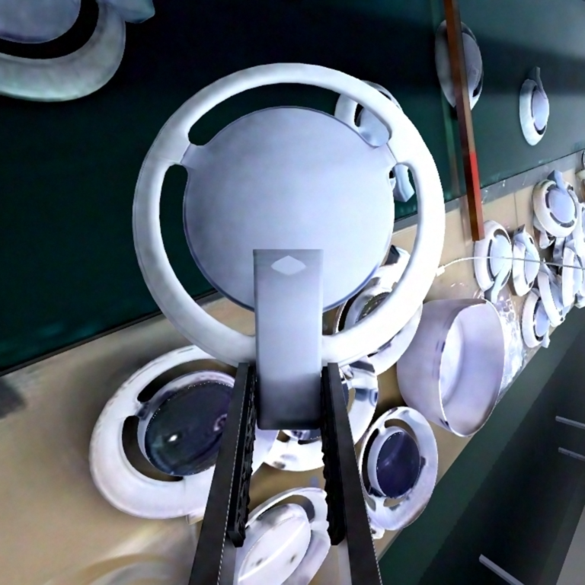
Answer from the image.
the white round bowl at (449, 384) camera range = 456 mm.
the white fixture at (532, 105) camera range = 606 mm.
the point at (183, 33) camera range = 235 mm.
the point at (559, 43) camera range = 735 mm.
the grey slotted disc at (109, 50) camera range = 197 mm.
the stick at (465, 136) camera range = 436 mm.
